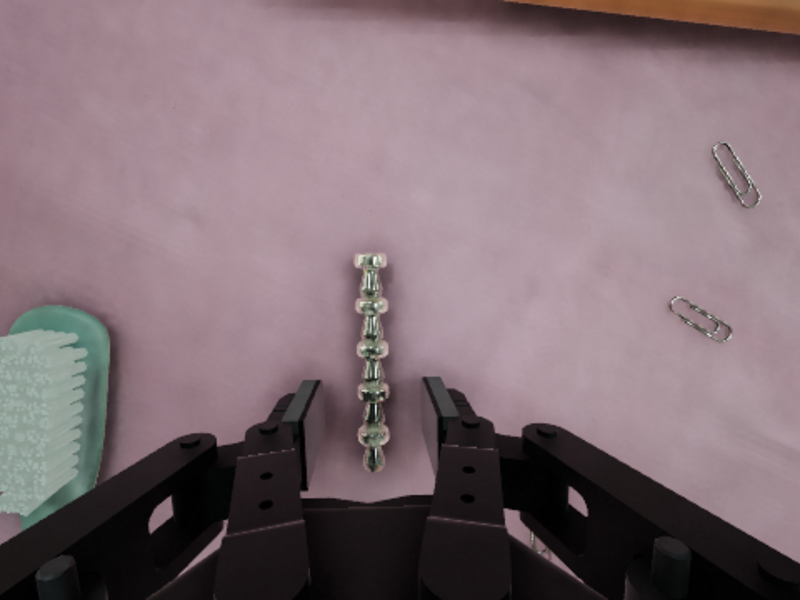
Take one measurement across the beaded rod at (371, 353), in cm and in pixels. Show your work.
True span ≈ 8.0 cm
Endpoints: (371, 253), (371, 471)
Span in the image = 471 - 253 = 218 px
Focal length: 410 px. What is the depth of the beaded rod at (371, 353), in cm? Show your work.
Distance from the camera = focal length · true span / span in the image = 410 · 8.0 / 218 = 15.0 cm
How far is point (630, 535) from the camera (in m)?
0.08
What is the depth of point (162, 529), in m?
0.10
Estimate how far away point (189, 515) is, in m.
0.10
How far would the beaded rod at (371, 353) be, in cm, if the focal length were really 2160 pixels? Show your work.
Distance from the camera = focal length · true span / span in the image = 2160 · 8.0 / 218 = 79.3 cm
